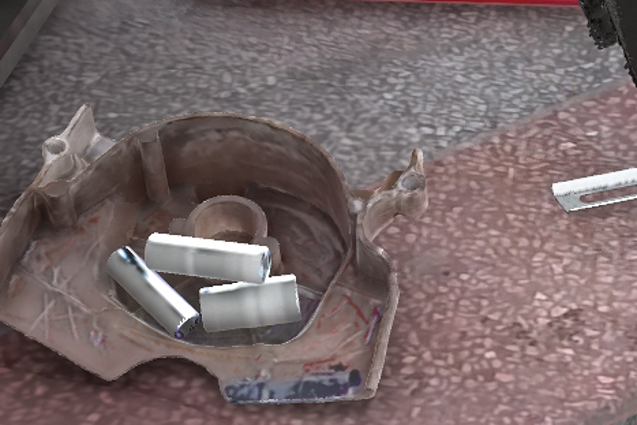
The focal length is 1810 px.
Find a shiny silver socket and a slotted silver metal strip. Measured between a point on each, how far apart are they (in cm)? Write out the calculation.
Shiny silver socket: at (210, 260), depth ≈ 74.2 cm
Slotted silver metal strip: at (564, 189), depth ≈ 83.9 cm
Offset in the image plane ≈ 16.6 cm
Depth offset = 83.9 - 74.2 = 9.7 cm
Distance = √(offset in the image plane² + depth offset²) = √(16.6² + 9.7²) = 19.2 cm
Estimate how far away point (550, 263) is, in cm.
79.7
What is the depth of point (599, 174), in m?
0.85
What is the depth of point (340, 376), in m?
0.72
